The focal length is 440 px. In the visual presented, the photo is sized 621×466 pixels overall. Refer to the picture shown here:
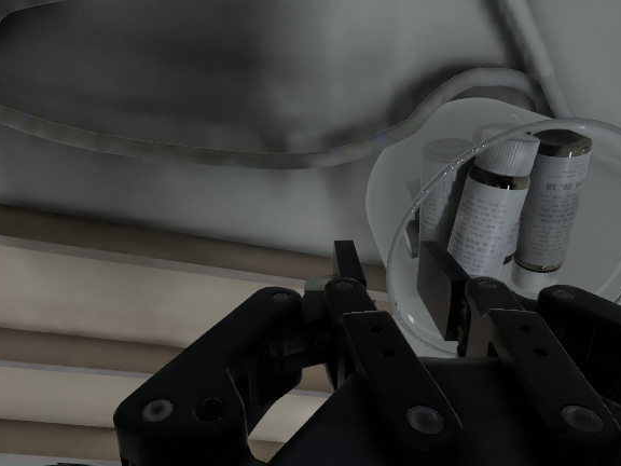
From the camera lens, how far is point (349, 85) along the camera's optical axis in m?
0.212

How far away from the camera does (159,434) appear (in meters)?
0.074

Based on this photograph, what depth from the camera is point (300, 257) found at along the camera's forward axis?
9.93 inches

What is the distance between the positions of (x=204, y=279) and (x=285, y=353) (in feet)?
0.487

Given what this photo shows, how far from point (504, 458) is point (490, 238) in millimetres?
122

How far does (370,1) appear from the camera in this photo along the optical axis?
195 mm

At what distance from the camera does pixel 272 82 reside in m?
0.208

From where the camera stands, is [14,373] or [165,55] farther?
[14,373]

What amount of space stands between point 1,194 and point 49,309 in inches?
2.94

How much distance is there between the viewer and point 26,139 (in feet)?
0.686

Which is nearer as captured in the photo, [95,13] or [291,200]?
[95,13]

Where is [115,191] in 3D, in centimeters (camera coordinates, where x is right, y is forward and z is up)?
(-10.2, 22.7, 2.2)

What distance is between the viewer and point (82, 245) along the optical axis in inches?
8.34

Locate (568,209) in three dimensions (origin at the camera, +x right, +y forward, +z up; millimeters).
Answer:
(112, 194, 10)

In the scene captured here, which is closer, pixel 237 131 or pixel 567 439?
pixel 567 439

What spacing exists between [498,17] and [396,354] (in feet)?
0.600

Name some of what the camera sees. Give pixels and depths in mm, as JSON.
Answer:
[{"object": "small bottle", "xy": [484, 252], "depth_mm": 184}]

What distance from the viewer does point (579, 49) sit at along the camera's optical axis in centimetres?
21.5
